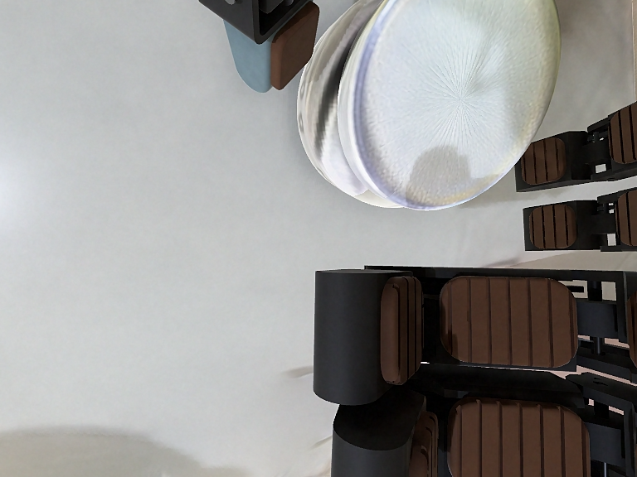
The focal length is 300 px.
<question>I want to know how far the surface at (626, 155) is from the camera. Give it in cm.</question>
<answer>~9.6 cm</answer>
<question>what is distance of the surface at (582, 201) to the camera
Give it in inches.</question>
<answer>~4.5 in</answer>
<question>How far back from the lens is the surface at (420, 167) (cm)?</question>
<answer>~10.3 cm</answer>
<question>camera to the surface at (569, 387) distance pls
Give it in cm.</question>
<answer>~6.4 cm</answer>
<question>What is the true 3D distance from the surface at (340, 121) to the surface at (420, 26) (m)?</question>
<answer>~0.034 m</answer>
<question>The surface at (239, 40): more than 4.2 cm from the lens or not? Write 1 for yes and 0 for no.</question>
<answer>1</answer>
